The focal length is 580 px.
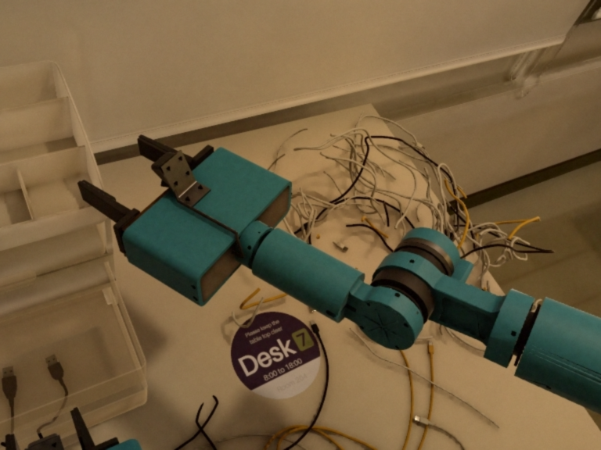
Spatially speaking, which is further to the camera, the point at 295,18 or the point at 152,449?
the point at 295,18

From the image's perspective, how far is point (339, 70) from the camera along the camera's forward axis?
0.983m

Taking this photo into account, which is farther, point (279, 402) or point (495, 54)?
point (495, 54)

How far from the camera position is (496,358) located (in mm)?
454

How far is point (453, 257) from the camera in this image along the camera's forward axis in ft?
1.670

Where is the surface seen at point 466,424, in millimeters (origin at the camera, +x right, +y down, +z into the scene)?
(224, 271, 786)

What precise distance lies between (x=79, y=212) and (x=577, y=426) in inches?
28.50

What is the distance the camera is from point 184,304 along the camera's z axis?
0.791 meters

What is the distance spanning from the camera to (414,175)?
0.898 m

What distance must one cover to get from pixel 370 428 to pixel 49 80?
1.869 ft

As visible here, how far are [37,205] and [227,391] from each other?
0.328 meters

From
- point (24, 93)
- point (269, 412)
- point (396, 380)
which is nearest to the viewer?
point (24, 93)

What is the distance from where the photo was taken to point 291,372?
772mm

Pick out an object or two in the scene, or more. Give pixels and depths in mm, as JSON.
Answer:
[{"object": "black usb cable", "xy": [314, 326], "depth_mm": 810}]

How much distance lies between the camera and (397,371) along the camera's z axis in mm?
806

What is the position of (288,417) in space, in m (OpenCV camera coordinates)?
(-0.015, 0.246, 0.738)

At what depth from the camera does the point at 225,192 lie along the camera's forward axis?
0.532 meters

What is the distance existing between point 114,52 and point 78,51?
0.045 m
